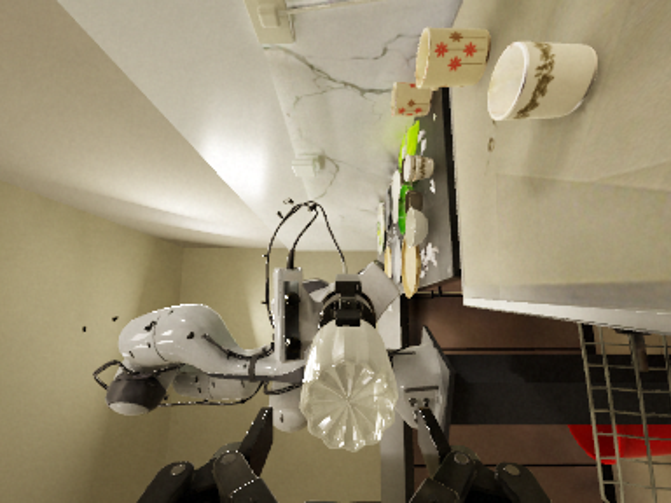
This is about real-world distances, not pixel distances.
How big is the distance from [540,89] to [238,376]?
582 millimetres

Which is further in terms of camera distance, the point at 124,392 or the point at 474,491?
the point at 124,392

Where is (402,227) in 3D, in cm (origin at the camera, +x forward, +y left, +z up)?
(101.5, -25.8, 8.6)

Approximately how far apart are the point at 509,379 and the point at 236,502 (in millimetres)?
708

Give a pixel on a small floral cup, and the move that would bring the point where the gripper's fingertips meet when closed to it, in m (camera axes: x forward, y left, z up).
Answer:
(525, 75), offset (0.061, -0.162, 0.258)

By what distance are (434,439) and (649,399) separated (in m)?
0.862

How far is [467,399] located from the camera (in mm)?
612

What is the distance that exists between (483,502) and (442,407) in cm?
56.3

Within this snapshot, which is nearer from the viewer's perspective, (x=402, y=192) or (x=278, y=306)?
(x=278, y=306)

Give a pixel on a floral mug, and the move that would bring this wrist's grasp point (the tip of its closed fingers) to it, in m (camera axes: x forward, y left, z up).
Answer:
(448, 63), offset (0.248, -0.172, 0.398)

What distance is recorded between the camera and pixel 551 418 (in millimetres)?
614

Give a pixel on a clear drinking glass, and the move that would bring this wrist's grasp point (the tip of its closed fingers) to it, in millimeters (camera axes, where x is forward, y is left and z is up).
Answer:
(352, 355), offset (4, -4, 34)

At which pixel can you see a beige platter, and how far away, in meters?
[406,261], 1.003 meters

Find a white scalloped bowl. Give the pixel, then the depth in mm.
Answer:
[420, 227], 717 mm

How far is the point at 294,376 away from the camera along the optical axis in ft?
1.505

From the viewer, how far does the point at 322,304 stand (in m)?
0.396

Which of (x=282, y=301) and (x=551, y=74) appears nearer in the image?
(x=551, y=74)

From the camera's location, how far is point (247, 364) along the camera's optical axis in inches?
19.76

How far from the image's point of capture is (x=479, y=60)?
1.371ft

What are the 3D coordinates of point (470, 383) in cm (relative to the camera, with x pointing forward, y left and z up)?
(60.3, -31.0, -30.2)

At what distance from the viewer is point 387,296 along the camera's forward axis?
40.2 centimetres

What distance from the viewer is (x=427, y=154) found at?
74.8cm
